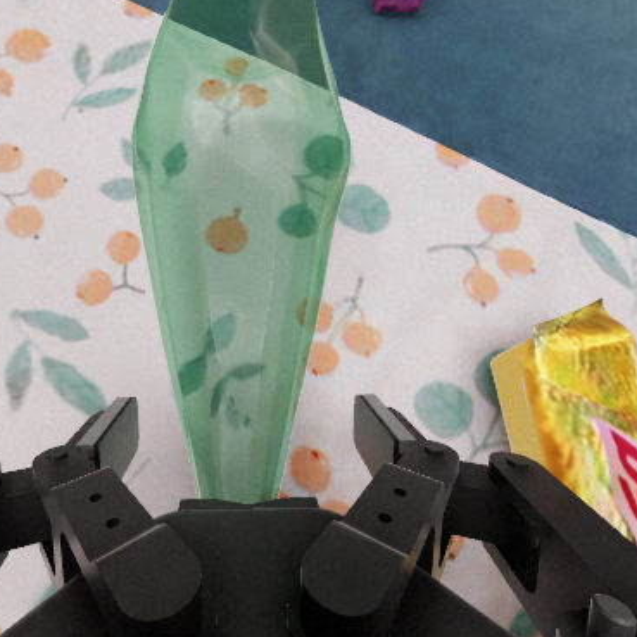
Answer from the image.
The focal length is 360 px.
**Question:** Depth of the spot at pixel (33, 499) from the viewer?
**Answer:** approx. 7.9 centimetres

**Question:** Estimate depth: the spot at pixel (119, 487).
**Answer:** approx. 7.0 centimetres

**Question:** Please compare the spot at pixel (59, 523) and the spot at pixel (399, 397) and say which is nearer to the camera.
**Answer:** the spot at pixel (59, 523)

